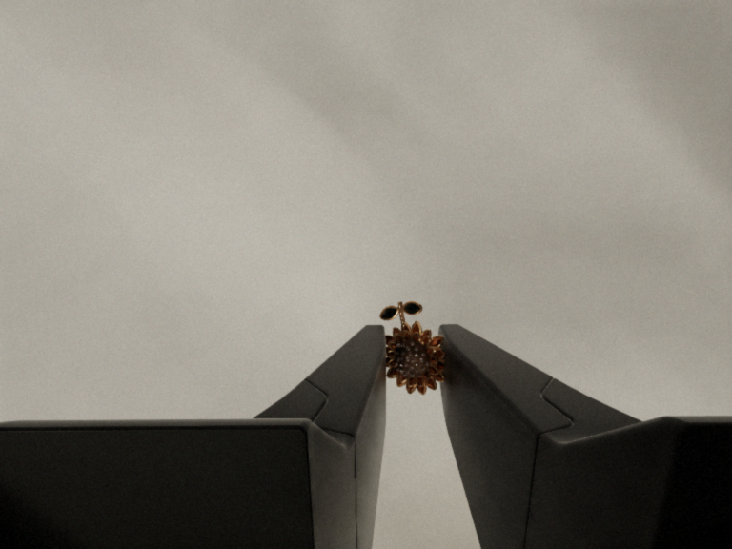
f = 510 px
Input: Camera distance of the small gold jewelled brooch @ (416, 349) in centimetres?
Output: 10.2 centimeters.
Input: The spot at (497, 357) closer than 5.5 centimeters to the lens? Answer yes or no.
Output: No.
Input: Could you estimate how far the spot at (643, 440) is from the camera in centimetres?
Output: 4.0 centimeters.
